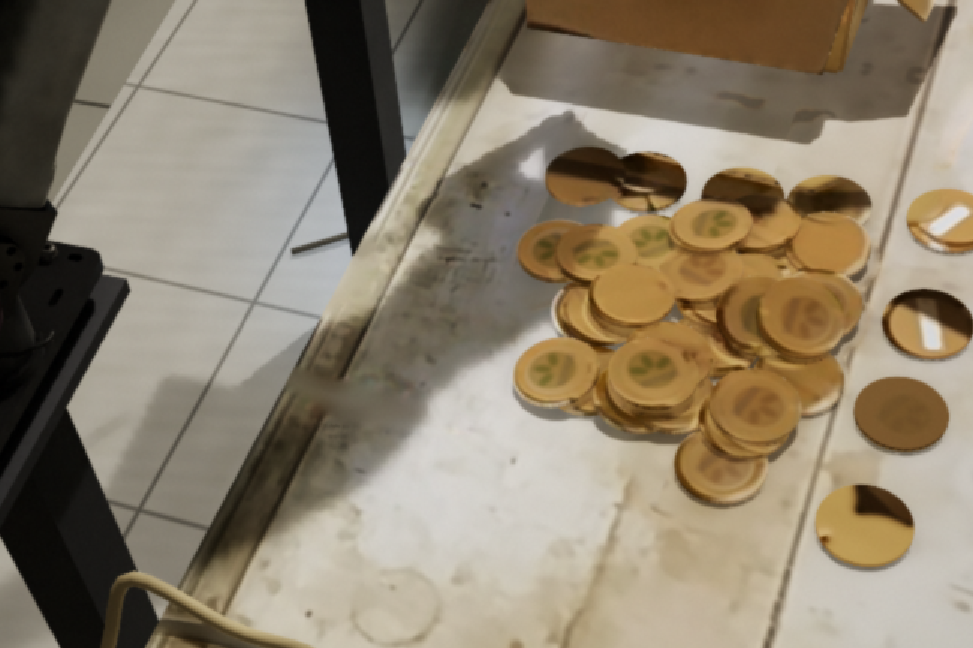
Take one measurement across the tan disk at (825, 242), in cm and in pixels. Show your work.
Actual size ≈ 4.9 cm
Endpoints: (793, 239), (870, 247)
Apparent size = √((870 − 793)² + (247 − 239)²) = 77 px
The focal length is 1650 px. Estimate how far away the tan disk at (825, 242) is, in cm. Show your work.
Distance = focal length × actual size ÷ apparent size = 1650 × 4.9 ÷ 77 = 105.0 cm
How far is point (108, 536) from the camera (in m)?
1.218
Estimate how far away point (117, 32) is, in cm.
221.0
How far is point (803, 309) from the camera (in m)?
1.028
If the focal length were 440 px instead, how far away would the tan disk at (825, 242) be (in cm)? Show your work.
Distance = focal length × actual size ÷ apparent size = 440 × 4.9 ÷ 77 = 28.0 cm
